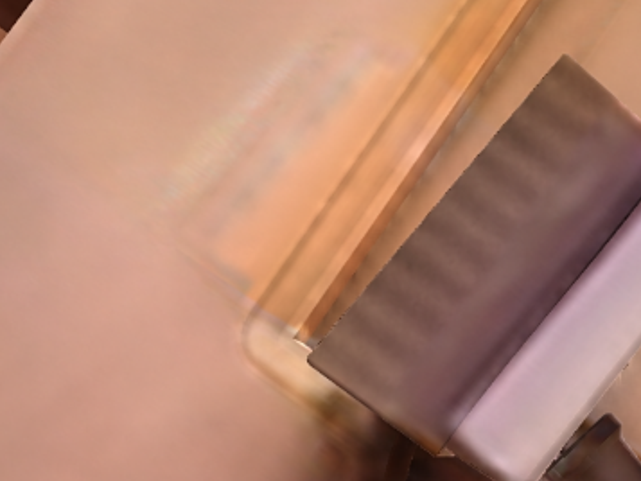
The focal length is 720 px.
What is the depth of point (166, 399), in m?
0.201
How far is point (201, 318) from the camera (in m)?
0.204
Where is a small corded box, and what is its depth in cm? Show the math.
Pixel: (514, 352)
Edge pixels: (434, 206), (625, 367)
Span in the image = sqrt((625 - 434)^2 + (367 - 206)^2) = 250 px
Real span ≈ 5.2 cm
Depth = focal length * real span / span in the image = 720 * 5.2 / 250 = 15.0 cm
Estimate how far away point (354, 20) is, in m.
0.214
